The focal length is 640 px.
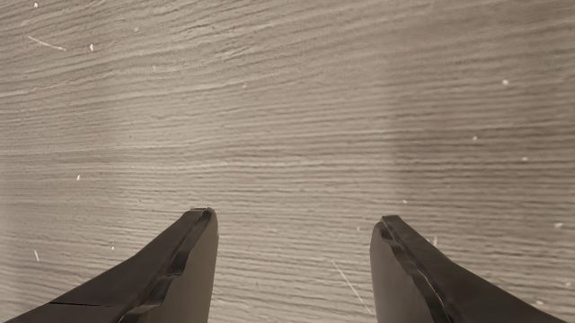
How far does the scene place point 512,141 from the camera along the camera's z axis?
21.0 centimetres

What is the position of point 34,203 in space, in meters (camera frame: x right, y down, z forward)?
(-0.153, 0.025, 0.386)

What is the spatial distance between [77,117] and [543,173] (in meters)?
0.247

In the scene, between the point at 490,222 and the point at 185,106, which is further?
the point at 185,106

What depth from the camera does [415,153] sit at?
0.761 feet

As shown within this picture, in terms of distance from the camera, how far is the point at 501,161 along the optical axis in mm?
213

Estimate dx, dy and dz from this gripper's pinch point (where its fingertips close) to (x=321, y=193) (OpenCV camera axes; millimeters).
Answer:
(12, 4, 114)

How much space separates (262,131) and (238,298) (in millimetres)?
79

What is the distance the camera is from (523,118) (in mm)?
208

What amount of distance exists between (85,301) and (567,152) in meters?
0.163

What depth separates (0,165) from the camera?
40.5cm

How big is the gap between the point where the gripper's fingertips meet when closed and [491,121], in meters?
0.099

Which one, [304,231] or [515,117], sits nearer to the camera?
[515,117]

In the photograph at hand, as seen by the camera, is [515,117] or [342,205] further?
[342,205]

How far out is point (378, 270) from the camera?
5.36 inches

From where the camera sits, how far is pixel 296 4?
25.6 centimetres

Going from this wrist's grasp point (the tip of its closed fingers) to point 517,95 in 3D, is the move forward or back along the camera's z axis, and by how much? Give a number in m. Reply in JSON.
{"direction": "forward", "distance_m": 0.063}

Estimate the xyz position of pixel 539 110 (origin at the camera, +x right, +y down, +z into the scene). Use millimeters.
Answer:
(81, -16, 204)

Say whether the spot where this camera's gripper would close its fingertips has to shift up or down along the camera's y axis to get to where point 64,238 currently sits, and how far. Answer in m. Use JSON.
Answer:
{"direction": "down", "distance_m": 0.035}

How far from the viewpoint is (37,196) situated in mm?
383

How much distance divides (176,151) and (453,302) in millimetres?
232

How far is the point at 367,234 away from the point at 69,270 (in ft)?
0.665

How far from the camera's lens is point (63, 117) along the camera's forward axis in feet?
1.178

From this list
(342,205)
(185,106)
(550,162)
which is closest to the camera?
(550,162)

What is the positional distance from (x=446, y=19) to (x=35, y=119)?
257 mm

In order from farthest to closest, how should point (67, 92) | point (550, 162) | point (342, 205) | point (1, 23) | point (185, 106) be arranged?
1. point (1, 23)
2. point (67, 92)
3. point (185, 106)
4. point (342, 205)
5. point (550, 162)

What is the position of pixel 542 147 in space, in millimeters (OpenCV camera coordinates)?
(82, -4, 205)
